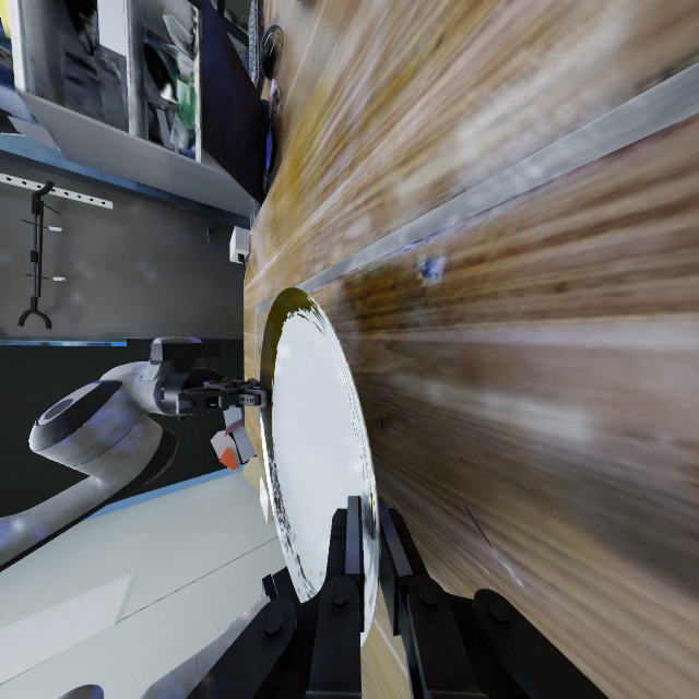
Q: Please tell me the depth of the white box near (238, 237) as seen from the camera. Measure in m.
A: 0.664 meters.
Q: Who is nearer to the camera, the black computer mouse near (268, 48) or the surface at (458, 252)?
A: The surface at (458, 252).
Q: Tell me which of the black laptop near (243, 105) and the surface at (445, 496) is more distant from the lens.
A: The black laptop near (243, 105).
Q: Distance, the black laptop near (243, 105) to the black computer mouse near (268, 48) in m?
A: 0.135 meters.
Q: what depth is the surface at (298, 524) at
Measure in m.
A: 0.206 meters.
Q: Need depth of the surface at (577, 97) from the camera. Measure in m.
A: 0.090 meters.
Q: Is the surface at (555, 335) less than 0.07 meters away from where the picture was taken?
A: No.
